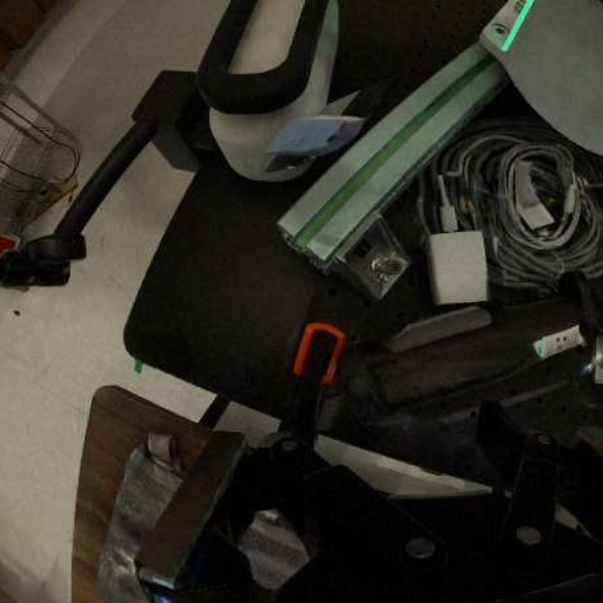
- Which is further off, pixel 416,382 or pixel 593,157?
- pixel 593,157
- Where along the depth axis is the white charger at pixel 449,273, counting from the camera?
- 22.2cm
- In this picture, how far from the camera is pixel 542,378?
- 22.9cm
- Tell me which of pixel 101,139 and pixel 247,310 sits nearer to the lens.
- pixel 247,310
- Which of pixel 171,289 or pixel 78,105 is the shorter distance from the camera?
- pixel 171,289
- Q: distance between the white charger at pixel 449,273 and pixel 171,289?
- 20.9cm
